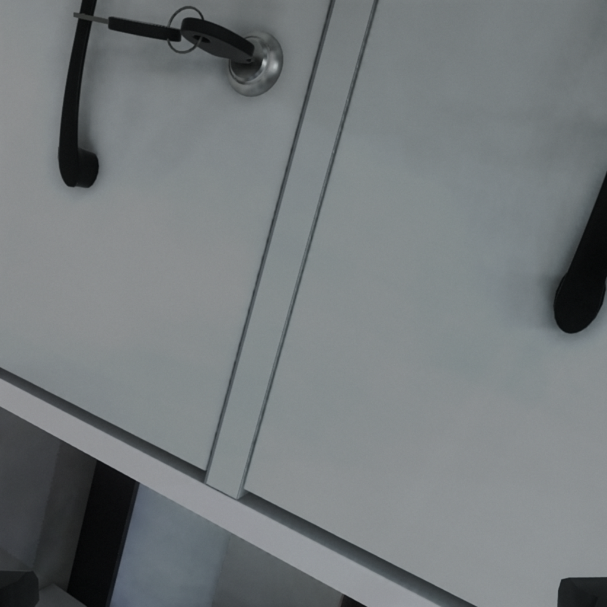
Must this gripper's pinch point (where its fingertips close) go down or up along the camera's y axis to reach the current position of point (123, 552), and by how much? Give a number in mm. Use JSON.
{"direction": "down", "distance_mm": 329}

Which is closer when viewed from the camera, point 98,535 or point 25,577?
point 25,577

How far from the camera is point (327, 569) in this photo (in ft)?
0.650

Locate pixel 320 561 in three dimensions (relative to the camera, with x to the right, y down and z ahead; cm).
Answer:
(0.6, 8.8, 19.9)

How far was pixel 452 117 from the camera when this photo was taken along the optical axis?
0.591 ft

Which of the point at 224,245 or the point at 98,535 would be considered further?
the point at 98,535

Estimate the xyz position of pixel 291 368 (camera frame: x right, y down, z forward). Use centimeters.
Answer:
(-0.4, 2.3, 20.4)

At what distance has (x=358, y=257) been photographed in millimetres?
193

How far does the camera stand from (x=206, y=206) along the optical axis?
218 millimetres

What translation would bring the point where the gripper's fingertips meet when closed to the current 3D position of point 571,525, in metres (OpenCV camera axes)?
(0.078, 0.016, 0.078)

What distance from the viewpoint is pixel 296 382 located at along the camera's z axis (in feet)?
0.667

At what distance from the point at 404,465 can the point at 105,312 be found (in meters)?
0.134

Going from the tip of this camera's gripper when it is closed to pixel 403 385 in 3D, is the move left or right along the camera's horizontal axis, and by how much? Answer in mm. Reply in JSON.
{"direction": "right", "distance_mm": 33}

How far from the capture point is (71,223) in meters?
0.247

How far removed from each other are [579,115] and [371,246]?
0.232ft

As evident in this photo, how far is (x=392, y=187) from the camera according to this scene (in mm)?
188

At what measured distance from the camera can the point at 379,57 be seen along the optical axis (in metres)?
0.189

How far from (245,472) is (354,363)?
0.194ft

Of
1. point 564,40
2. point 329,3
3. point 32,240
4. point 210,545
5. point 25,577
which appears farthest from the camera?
point 210,545

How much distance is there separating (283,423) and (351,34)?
13.4 cm

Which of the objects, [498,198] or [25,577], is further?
[498,198]

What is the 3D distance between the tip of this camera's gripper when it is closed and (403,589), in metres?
0.113

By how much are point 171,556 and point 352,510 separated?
2.438ft

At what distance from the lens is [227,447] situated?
214 mm

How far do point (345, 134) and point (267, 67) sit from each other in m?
0.038

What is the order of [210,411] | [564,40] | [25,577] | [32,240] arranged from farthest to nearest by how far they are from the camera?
1. [32,240]
2. [210,411]
3. [564,40]
4. [25,577]

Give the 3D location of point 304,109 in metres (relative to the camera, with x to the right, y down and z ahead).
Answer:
(0.001, -0.066, 0.200)
